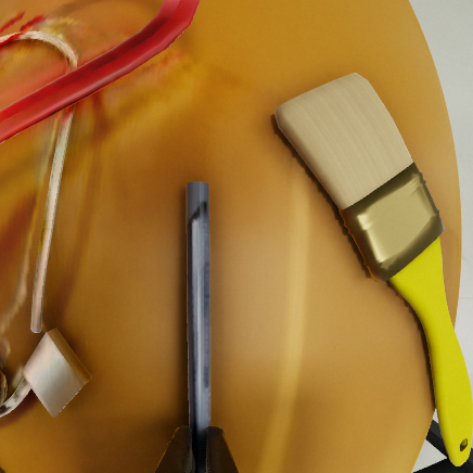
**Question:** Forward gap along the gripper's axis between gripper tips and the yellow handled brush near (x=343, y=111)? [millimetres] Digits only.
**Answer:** 28

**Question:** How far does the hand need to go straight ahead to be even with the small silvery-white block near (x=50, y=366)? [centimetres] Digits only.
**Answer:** 0.6

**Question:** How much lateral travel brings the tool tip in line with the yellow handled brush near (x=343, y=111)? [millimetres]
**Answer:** right: 45

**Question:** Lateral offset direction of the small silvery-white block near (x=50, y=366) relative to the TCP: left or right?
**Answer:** left

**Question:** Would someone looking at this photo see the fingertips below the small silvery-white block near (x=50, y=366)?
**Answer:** yes

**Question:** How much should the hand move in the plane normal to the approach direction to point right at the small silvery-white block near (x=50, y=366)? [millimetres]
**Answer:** left: 50, up: 24

